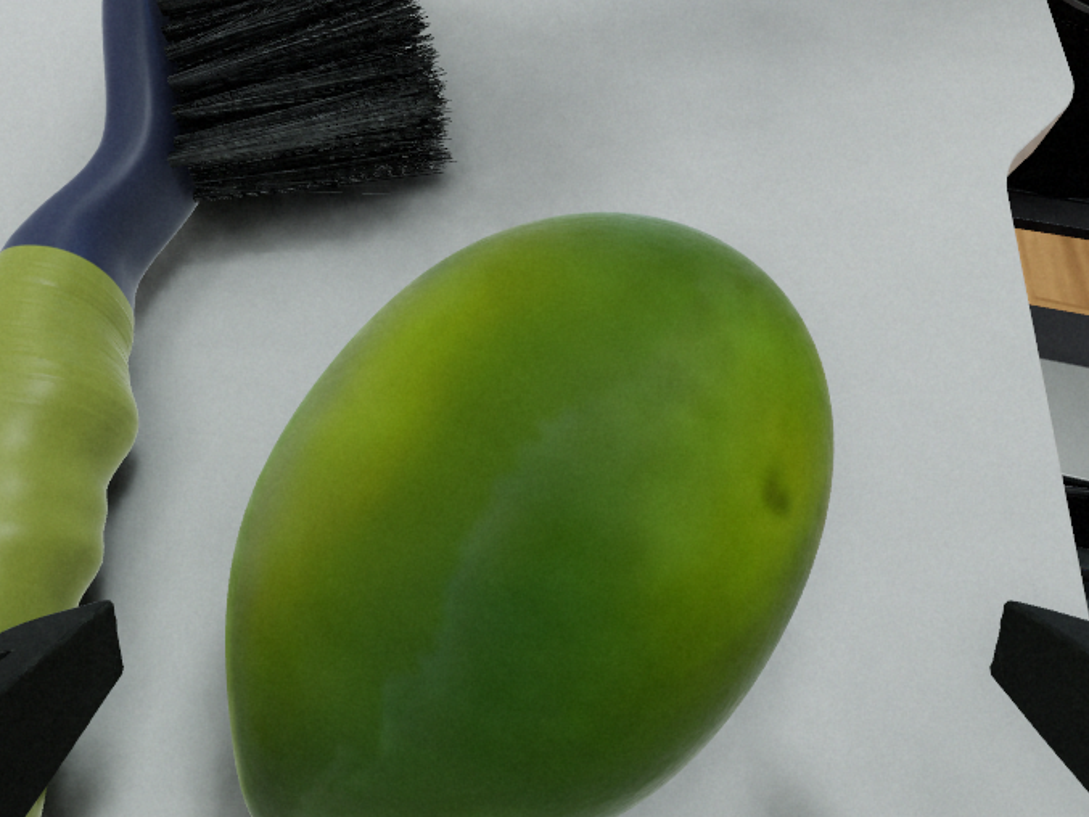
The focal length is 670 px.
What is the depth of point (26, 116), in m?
0.19
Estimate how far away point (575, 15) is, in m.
0.23
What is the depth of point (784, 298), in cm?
7.6
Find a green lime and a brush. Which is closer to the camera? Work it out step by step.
Green lime: pixel (505, 586), depth ≈ 5.4 cm
Brush: pixel (13, 497), depth ≈ 9.2 cm
Comparison: 5.4 < 9.2
Closer: green lime
